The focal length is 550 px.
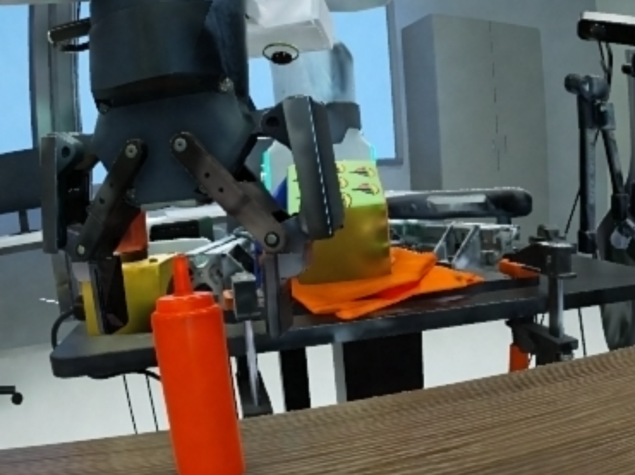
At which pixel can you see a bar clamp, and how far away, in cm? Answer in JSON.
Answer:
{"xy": [546, 261], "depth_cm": 43.9}

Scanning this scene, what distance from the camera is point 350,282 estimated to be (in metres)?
0.465

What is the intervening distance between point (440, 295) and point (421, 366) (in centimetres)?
8.5

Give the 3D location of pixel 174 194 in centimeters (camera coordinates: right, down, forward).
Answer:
(-6.4, -2.0, 23.9)

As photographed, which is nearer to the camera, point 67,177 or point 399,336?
point 67,177

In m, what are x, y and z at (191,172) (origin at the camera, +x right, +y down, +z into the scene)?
(-0.054, -0.028, 0.229)

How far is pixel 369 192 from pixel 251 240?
0.199m

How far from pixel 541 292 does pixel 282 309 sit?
0.311m

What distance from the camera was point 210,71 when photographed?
217mm

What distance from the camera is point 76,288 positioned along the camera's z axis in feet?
1.713

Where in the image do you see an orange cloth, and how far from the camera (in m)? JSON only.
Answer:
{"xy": [421, 271], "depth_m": 0.465}

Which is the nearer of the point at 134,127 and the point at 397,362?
the point at 134,127

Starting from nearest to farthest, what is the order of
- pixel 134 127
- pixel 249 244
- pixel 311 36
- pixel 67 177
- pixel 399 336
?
1. pixel 134 127
2. pixel 67 177
3. pixel 311 36
4. pixel 399 336
5. pixel 249 244

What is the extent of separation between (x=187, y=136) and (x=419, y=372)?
36.9cm

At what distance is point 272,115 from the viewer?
22.2 cm

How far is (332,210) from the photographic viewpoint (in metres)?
0.224

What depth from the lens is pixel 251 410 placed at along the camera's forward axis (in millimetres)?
377

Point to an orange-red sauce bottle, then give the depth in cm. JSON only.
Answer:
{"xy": [203, 429], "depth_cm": 23.9}

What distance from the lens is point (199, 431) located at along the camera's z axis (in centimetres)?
23.9

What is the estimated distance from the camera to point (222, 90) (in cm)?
22.9
